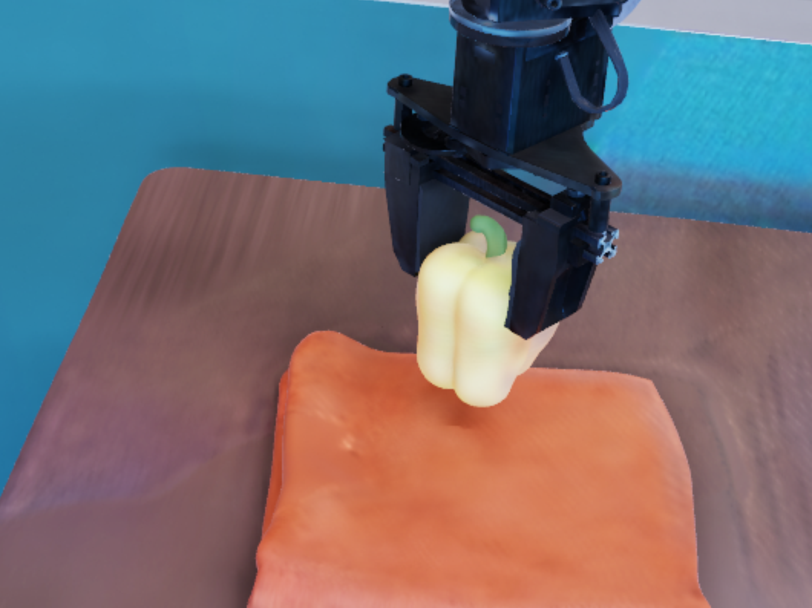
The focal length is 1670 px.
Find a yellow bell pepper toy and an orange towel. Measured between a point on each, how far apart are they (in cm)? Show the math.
Yellow bell pepper toy: pixel (449, 346), depth ~ 58.8 cm
Orange towel: pixel (613, 535), depth ~ 57.5 cm
Difference in the image plane ~ 8.5 cm
Depth difference = 58.8 - 57.5 = 1.3 cm
Distance = sqrt(difference in the image plane**2 + depth difference**2) = sqrt(8.5**2 + 1.3**2) = 8.6 cm
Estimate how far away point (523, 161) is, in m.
0.54
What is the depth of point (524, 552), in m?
0.56
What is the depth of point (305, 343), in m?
0.64
